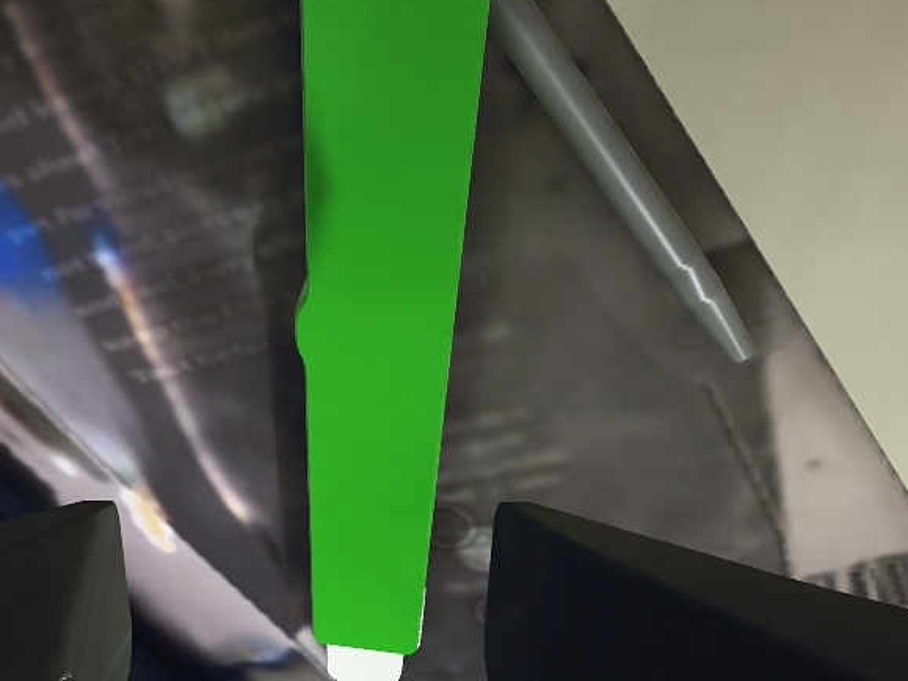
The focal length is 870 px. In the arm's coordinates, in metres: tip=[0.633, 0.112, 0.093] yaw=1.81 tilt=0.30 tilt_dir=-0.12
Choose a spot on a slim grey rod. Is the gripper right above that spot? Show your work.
Slim grey rod: at (516, 7)
Spot straight below the gripper: (346, 344)
Gap right in the picture ≈ 0.014 m
Gap up in the picture ≈ 0.034 m
Picture right, in the arm's axes = (cos(yaw), sin(yaw)) = (cos(1.81), sin(1.81)) = (-0.237, 0.972)
Picture up, in the arm's axes = (-sin(yaw), cos(yaw)) = (-0.972, -0.237)
Move = gap right × picture right + gap up × picture up = 0.014 × (-0.237, 0.972) + 0.034 × (-0.972, -0.237) = (-0.036, 0.006) m
Target = tip + move = (0.633, 0.112) + (-0.036, 0.006) = (0.597, 0.118) m
Distance to move = √((-0.036)² + 0.006²) = 0.036 m
Lined up (within 0.02 m)? 0.036 ≥ 0.02, so no
